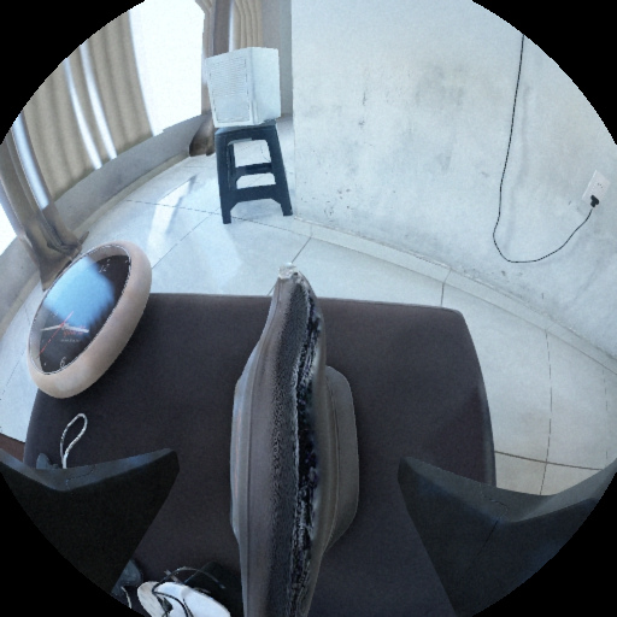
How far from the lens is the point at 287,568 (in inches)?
1.69

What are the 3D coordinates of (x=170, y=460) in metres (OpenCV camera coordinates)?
(-0.052, 0.058, 0.068)

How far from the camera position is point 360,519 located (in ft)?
0.429

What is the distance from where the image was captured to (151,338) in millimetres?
225

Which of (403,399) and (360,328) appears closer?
(403,399)

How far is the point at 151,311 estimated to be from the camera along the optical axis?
0.246 m

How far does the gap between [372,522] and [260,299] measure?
0.792 ft

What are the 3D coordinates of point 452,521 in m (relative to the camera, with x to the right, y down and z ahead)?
(0.037, 0.055, 0.037)

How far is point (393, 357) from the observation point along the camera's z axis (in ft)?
0.698

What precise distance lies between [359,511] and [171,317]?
26.4cm

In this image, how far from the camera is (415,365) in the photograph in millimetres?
207

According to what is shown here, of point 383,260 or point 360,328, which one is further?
point 383,260

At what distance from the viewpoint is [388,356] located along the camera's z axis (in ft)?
0.701

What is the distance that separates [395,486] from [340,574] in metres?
0.089

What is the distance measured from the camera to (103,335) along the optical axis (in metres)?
0.177

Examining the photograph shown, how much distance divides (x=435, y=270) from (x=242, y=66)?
3.843 feet

